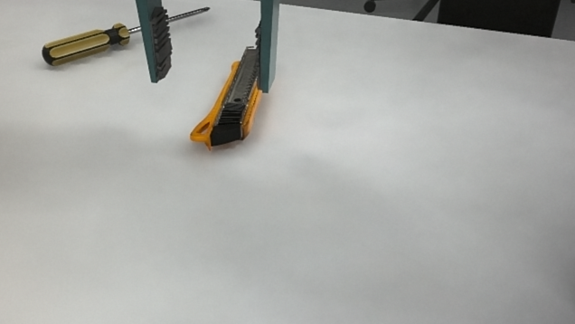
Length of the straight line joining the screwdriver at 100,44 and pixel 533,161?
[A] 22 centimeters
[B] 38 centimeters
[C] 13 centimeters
B
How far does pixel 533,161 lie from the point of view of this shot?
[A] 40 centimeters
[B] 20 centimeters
A
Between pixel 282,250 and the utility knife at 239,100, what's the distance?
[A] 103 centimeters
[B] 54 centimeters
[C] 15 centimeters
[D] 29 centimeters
C
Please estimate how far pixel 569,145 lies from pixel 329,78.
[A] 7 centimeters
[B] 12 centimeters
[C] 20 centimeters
C
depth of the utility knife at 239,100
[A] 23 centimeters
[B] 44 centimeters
B
